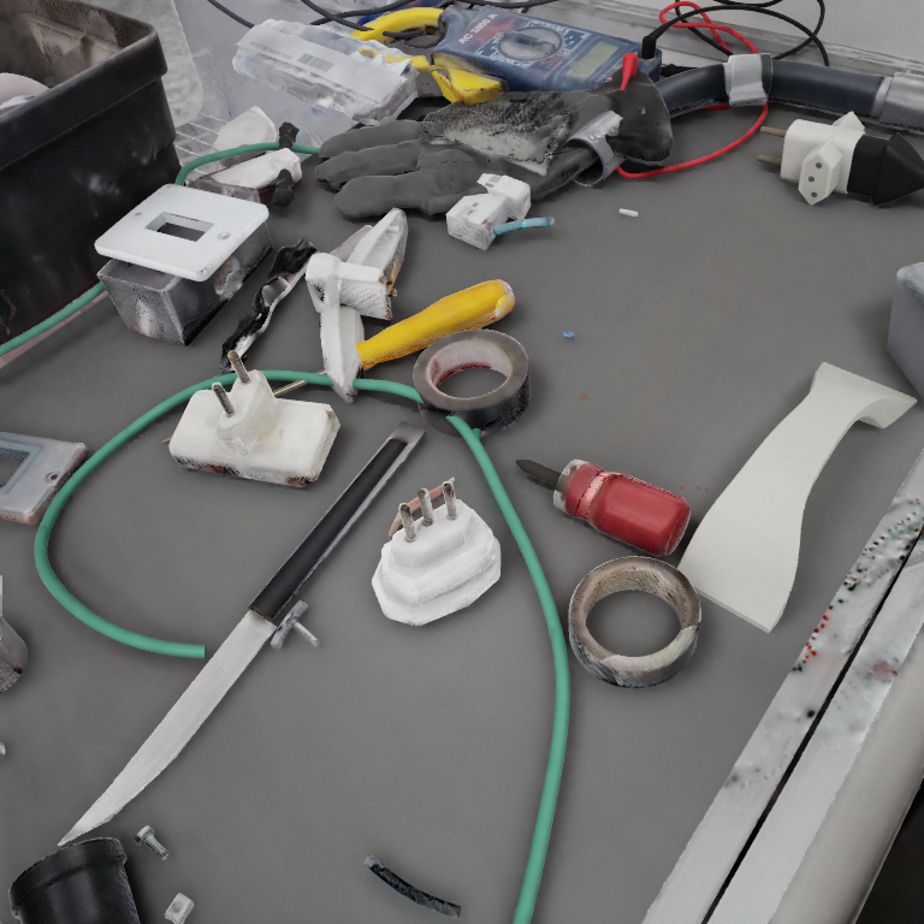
**Can you see whether the off-white curved handle at x=750, y=513 or the dark curved pipe at x=896, y=112 is farther from the camera? Return JSON.**
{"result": "dark curved pipe"}

**Which one is more in the foreground, the red stubby screwdriver at x=646, y=517 or the dark grey glove at x=442, y=153? Return JSON.**
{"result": "red stubby screwdriver"}

**Is the red stubby screwdriver at x=646, y=517 more than 2 in in width? Return JSON.**
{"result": false}

